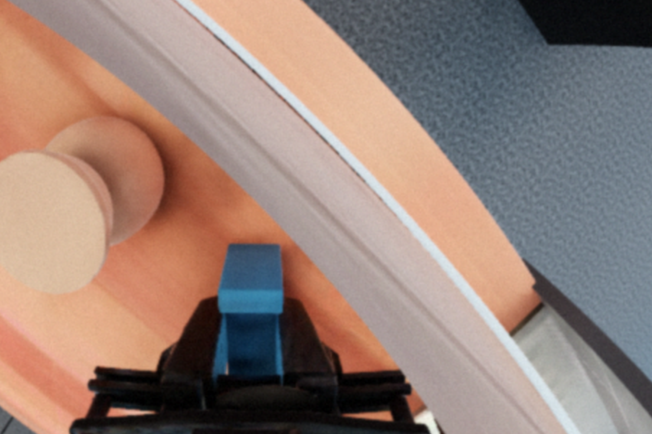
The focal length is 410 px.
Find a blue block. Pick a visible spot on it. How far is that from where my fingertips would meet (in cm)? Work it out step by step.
Where the fingertips would meet: pixel (253, 320), depth: about 15.5 cm
Blue block: pixel (258, 291), depth: about 12.3 cm
Forward = object depth - fingertip depth = 12.3 - 15.5 = -3.2 cm
Right of the fingertips: about 0.3 cm
Down from the fingertips: about -1.7 cm
Distance = sqrt(forward^2 + right^2 + down^2) = sqrt((-3.2)^2 + 0.3^2 + (-1.7)^2) = 3.6 cm
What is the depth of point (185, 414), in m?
0.095
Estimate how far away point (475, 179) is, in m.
0.688
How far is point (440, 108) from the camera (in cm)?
64.6
